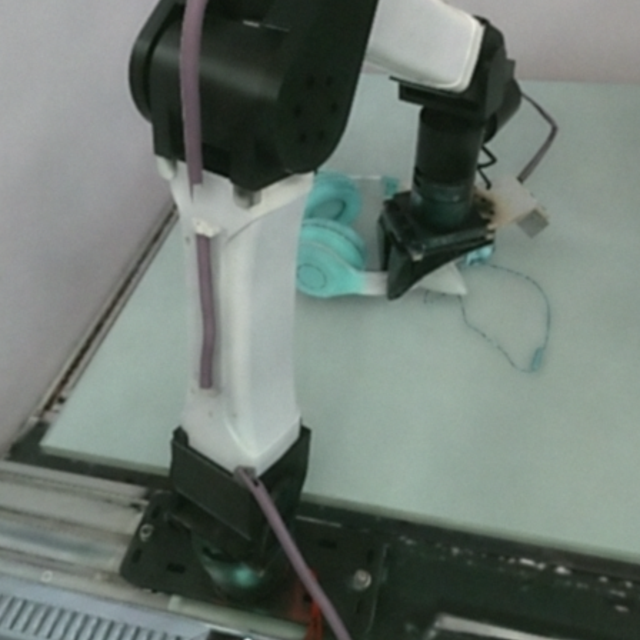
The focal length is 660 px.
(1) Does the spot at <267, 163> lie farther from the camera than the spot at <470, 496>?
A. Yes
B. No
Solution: B
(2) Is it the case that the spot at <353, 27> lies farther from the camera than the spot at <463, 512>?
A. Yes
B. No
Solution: B
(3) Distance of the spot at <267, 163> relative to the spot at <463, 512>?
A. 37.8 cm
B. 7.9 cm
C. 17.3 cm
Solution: A
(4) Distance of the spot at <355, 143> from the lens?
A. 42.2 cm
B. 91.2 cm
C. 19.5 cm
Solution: B
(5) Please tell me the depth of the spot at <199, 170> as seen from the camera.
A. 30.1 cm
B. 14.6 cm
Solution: A
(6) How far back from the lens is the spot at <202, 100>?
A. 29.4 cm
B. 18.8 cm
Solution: A
